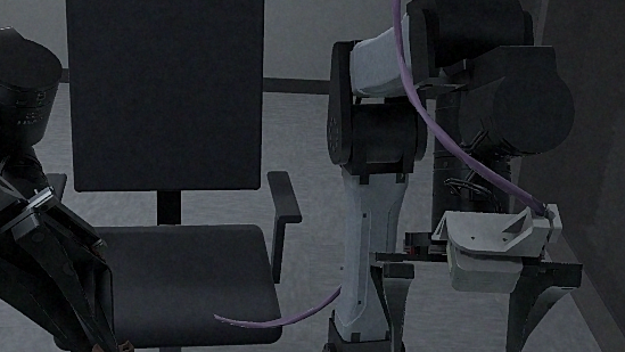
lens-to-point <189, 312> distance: 1.7m
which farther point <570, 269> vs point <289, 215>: point <289, 215>
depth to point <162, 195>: 2.1m
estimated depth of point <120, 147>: 2.0m
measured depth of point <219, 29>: 1.9m
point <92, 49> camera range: 1.9m
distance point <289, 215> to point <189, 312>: 0.3m
